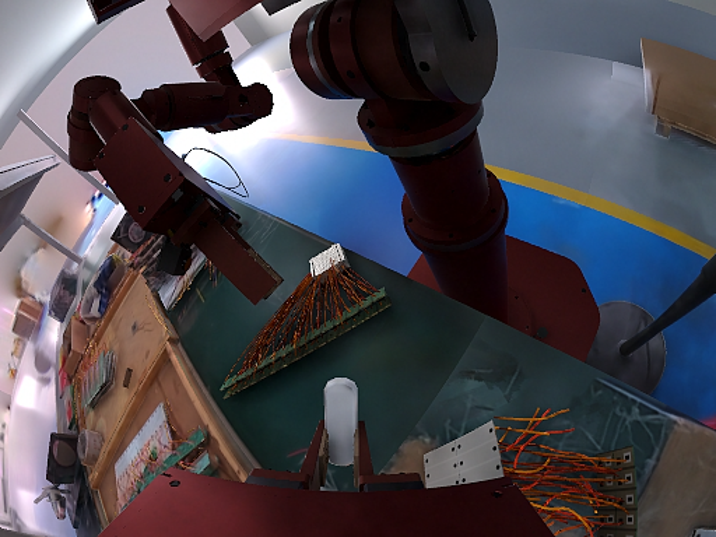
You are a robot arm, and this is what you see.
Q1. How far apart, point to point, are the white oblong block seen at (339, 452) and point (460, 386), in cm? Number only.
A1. 16.8

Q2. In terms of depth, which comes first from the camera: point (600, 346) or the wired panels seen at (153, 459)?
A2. wired panels seen at (153, 459)

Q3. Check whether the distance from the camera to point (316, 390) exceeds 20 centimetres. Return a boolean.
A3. True

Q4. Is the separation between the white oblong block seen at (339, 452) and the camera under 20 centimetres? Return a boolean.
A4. True

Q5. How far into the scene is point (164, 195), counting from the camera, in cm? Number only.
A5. 16.0

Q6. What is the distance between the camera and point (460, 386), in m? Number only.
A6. 0.287

